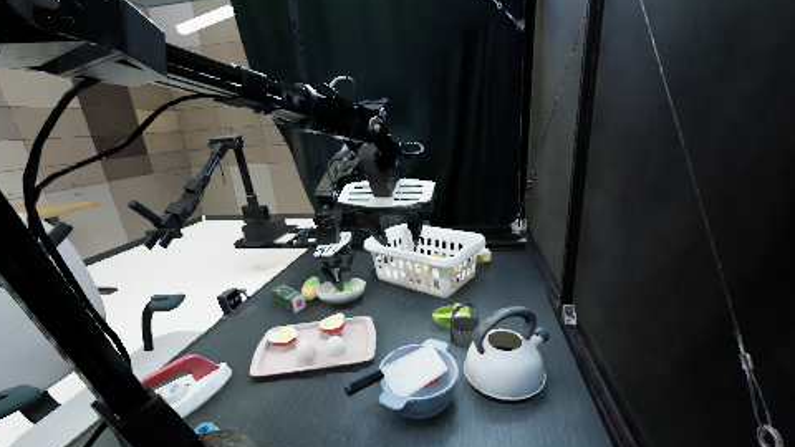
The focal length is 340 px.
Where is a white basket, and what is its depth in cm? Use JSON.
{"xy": [476, 247], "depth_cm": 81.8}
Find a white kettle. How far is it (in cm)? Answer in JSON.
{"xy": [496, 356], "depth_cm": 50.9}
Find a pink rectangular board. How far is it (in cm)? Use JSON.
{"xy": [272, 356], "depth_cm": 64.3}
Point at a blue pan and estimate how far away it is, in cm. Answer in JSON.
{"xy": [431, 404], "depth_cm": 45.9}
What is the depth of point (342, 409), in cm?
51.6
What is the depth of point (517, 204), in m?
1.23
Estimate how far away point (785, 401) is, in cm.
22.4
